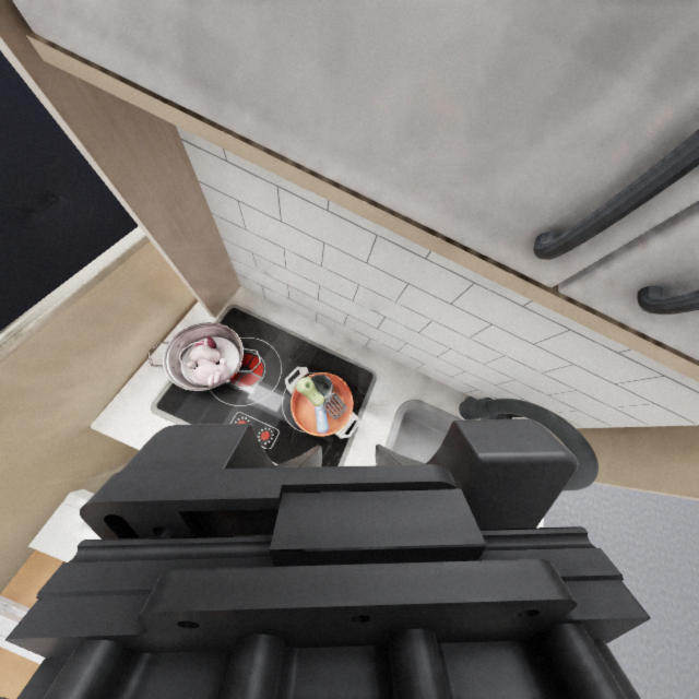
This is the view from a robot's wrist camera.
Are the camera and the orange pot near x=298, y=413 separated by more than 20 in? no
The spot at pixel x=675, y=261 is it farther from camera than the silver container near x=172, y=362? no
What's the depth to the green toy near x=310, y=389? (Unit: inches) ~11.7 in
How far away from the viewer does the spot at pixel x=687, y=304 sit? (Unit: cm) ~8.4 cm
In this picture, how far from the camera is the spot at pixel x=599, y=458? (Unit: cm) ~30.7 cm
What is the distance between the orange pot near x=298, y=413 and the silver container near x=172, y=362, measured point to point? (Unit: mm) ~183 mm
